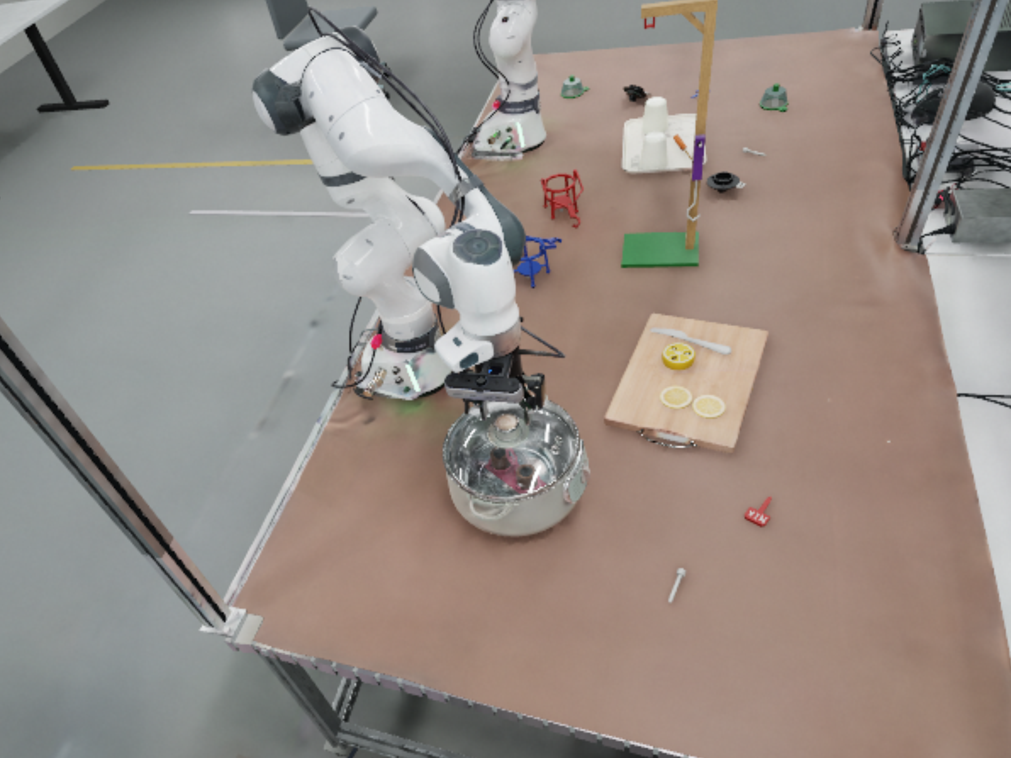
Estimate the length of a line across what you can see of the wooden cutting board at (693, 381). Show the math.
Real span ≈ 24.3 cm
Endpoints: (629, 363), (749, 398)
Span in pixels = √((749 - 629)² + (398 - 363)²) = 125 px
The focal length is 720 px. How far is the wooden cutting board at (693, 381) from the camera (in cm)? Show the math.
Distance = focal length × real span / span in pixels = 720 × 24.3 / 125 = 140.0 cm
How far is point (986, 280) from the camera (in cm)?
151.9
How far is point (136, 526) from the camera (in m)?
1.060
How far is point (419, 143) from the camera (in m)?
1.079
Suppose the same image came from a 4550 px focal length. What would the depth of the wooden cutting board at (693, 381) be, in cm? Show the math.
Distance = focal length × real span / span in pixels = 4550 × 24.3 / 125 = 884.5 cm
